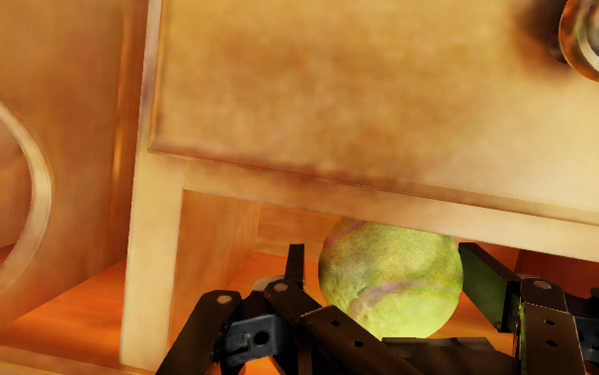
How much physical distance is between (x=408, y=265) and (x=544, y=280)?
0.044 metres

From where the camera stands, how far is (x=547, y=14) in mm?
77

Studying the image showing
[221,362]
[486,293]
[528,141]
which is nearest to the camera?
[528,141]

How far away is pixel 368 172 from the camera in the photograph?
8.6 cm

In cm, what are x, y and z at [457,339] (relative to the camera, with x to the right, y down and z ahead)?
(4.3, 4.1, 9.0)

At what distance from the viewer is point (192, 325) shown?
94 mm

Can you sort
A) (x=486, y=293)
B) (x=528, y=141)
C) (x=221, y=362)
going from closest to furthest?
(x=528, y=141) → (x=221, y=362) → (x=486, y=293)

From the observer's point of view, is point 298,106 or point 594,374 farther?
point 594,374

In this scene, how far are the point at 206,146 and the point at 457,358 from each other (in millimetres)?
84

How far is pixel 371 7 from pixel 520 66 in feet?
0.127

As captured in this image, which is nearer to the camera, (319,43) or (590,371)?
(319,43)

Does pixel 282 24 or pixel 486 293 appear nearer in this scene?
pixel 282 24

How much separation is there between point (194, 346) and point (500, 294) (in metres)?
0.107

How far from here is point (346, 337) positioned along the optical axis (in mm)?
81

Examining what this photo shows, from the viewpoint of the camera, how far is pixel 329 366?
92 millimetres

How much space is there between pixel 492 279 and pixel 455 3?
99 millimetres

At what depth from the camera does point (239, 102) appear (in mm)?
86

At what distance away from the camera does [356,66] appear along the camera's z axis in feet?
0.270

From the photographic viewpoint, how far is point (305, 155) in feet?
0.283

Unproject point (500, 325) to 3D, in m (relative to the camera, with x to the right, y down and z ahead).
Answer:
(0.074, 0.050, 0.122)

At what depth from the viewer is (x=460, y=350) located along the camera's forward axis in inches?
3.37

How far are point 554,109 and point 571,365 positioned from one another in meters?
0.058

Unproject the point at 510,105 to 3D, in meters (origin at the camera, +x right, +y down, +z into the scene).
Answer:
(0.052, -0.020, 0.080)
